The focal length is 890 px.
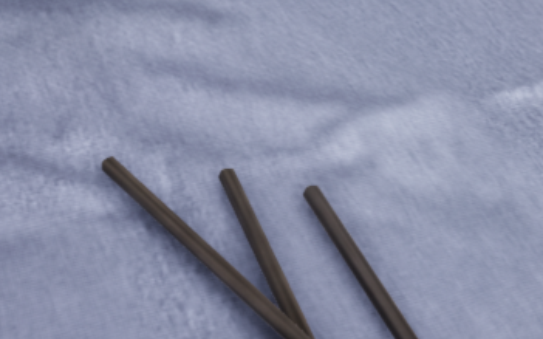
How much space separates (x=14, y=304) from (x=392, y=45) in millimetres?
219

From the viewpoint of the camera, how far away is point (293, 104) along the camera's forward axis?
0.399 metres

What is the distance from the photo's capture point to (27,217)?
0.340 m

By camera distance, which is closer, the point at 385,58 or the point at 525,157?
the point at 525,157

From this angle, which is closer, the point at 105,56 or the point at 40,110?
the point at 40,110

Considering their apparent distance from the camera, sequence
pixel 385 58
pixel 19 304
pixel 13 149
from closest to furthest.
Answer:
pixel 19 304 < pixel 13 149 < pixel 385 58

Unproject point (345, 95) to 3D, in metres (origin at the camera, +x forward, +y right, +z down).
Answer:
(0.406, 0.034, -0.034)

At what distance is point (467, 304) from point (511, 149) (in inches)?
3.48

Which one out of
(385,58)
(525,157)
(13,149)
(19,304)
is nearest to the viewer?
(19,304)

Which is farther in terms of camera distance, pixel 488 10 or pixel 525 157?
pixel 488 10

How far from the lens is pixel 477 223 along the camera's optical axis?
0.363m

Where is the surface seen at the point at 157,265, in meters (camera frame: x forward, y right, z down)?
(0.333, -0.043, 0.036)

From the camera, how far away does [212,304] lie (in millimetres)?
324

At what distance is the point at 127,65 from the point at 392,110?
4.79 inches

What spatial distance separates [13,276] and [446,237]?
16.7 cm

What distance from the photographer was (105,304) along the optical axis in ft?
1.047

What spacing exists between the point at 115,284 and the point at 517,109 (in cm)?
20.2

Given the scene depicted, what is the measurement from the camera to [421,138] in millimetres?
392

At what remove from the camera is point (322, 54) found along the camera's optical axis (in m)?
0.424

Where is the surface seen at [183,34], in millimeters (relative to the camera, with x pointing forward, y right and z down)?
(424, -42, -64)

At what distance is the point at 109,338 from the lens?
0.310 metres

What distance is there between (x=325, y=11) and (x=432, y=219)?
5.33 inches

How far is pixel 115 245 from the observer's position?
33.7cm
